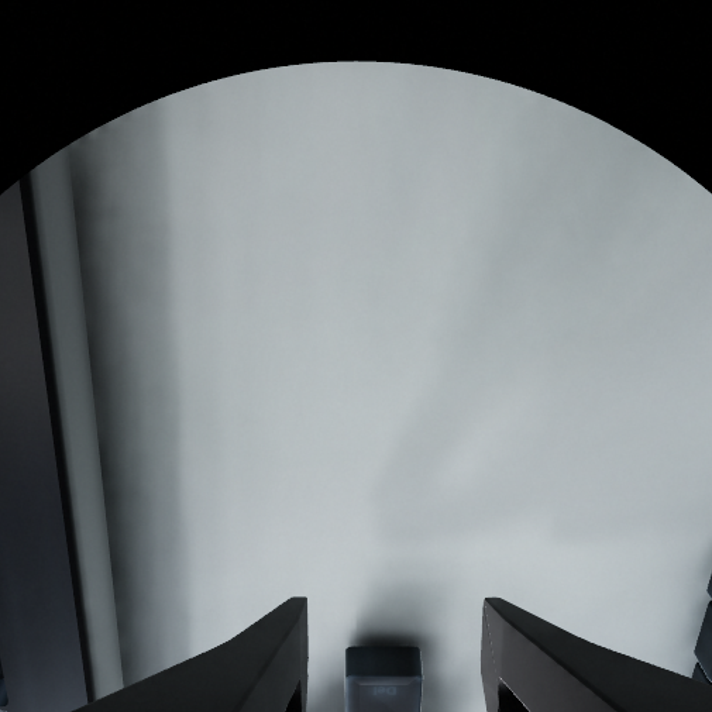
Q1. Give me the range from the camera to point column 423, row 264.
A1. Maybe 123 mm.

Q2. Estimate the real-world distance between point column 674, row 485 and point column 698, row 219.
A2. The distance is about 52 mm.

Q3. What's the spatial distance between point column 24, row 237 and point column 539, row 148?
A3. Just about 77 mm.

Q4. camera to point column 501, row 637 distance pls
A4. 108 mm, roughly.

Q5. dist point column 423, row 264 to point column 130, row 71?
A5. The distance is about 108 mm.

